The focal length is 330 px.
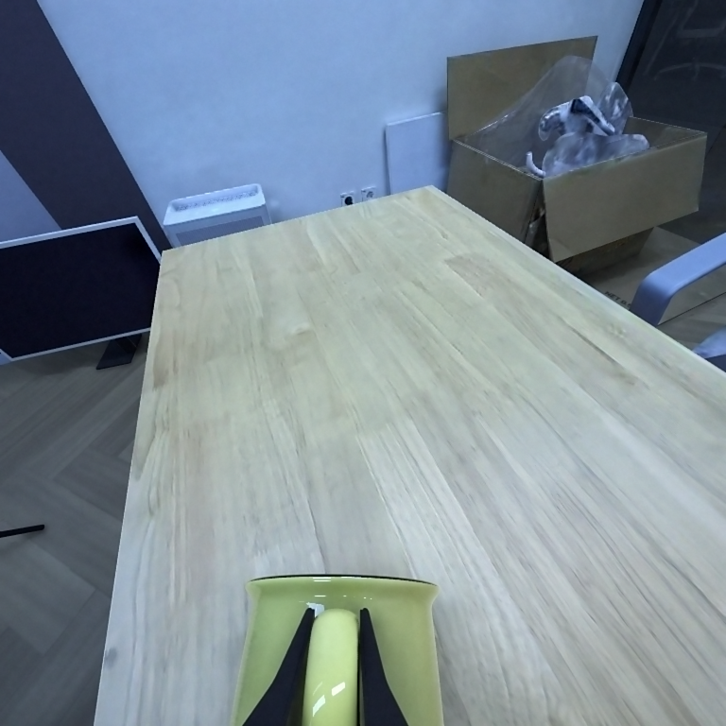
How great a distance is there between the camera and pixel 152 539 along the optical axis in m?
0.242

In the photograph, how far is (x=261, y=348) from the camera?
0.373 meters

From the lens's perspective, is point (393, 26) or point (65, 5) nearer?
point (65, 5)

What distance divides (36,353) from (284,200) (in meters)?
1.168

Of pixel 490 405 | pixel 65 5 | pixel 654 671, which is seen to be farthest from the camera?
pixel 65 5

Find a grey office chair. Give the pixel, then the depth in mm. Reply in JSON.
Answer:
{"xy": [682, 276], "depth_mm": 464}

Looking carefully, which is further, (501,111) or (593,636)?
(501,111)

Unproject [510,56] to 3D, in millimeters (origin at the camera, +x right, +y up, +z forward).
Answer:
(603, 1249, 1349)

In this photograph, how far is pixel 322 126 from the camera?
4.470 ft

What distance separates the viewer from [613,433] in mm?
263

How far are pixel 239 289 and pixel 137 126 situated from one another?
118.7 centimetres

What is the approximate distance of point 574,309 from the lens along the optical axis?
1.200ft

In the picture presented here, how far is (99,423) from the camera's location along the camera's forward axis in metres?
1.221

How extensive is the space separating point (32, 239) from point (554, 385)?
145.9 centimetres

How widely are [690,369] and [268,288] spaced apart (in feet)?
1.522

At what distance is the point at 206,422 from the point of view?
31.0cm

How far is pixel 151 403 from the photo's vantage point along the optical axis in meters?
0.333

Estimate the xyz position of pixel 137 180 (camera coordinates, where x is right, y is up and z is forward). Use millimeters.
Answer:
(-858, 696, 1260)
